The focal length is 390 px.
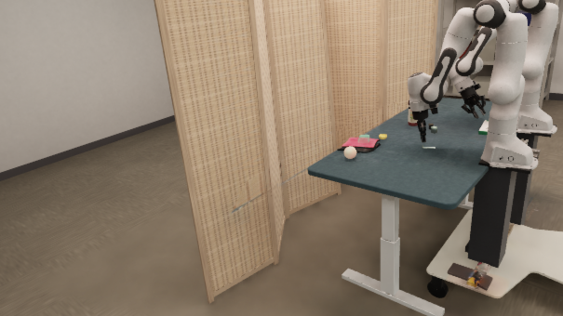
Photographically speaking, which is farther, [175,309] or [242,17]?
[175,309]

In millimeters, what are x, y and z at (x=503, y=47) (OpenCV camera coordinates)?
(899, -446, 1593)

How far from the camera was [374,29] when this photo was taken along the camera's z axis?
2993 mm

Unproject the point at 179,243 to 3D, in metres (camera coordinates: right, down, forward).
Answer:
(-0.722, 0.606, 2.761)

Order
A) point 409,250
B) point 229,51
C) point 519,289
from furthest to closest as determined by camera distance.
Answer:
point 409,250, point 519,289, point 229,51

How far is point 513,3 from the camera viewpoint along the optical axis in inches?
75.93

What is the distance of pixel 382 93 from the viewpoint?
3139mm

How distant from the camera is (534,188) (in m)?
3.001

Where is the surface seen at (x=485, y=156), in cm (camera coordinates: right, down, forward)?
(92.9, -0.6, 179.5)

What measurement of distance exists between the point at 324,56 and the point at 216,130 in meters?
1.136

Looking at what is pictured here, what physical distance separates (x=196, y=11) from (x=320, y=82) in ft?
3.987

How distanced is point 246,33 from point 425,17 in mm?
1795

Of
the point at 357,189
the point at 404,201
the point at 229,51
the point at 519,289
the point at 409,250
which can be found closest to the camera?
the point at 229,51

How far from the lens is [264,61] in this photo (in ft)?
7.424

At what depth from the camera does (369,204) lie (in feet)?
9.904

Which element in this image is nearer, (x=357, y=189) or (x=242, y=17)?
(x=242, y=17)

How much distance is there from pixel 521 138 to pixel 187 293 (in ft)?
6.713

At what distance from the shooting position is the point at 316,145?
291.2cm

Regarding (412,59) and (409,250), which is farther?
(412,59)

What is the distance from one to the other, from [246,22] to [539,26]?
1419 mm

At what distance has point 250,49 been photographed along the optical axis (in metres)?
1.970

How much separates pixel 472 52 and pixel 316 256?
1.466m

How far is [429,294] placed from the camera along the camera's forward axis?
6.865ft
